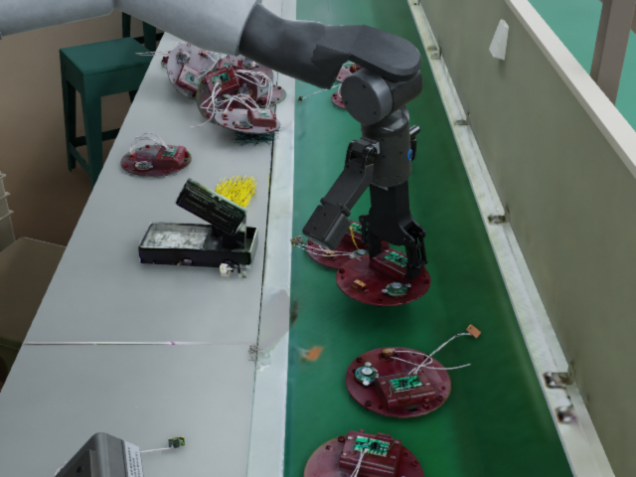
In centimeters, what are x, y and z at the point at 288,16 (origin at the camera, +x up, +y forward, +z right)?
(60.3, 227.8, -8.0)

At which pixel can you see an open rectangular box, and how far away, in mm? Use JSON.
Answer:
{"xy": [220, 213], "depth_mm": 1190}

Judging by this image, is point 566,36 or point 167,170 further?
point 566,36

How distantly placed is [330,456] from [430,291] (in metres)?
0.350

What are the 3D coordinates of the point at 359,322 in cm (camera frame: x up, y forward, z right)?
(-11.1, 111.2, 5.5)

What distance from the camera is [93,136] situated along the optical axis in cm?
277.4

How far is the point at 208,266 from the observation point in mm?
1219

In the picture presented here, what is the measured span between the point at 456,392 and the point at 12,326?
0.909 meters

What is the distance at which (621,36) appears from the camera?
1014 mm

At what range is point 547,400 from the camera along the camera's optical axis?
3.216 ft

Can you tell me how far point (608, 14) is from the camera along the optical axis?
100.2 centimetres

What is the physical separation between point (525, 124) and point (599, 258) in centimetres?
36.4

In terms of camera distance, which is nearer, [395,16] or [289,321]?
[289,321]

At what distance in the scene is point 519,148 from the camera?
127.3 centimetres

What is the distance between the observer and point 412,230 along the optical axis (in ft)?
3.508

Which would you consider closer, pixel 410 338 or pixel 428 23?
pixel 410 338

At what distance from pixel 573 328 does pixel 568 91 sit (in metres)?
0.290

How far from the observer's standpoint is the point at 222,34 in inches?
36.57
